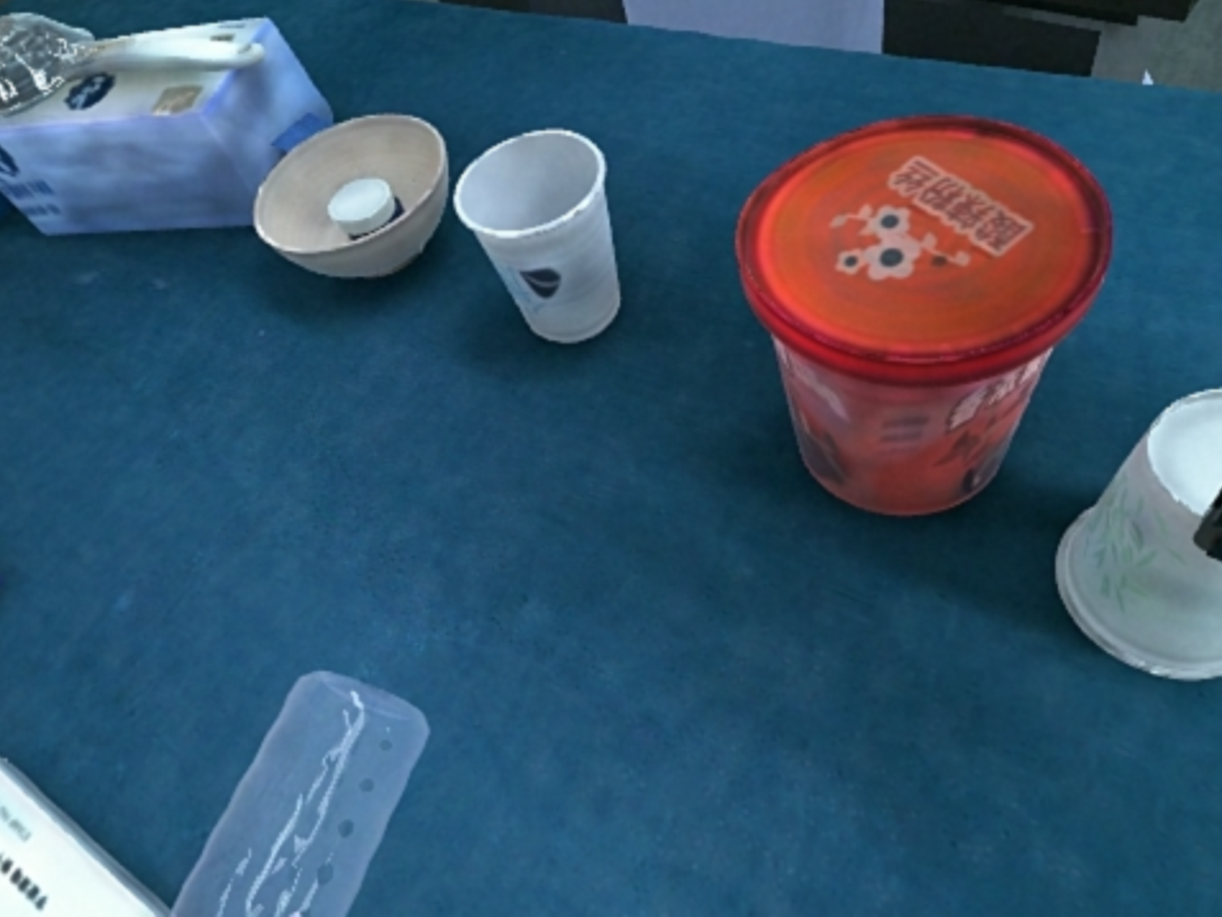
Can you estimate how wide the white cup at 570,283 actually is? 62 millimeters
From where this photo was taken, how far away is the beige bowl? 535 millimeters
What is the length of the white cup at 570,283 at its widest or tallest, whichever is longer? 102 millimeters
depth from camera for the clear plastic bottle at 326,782 305 millimeters
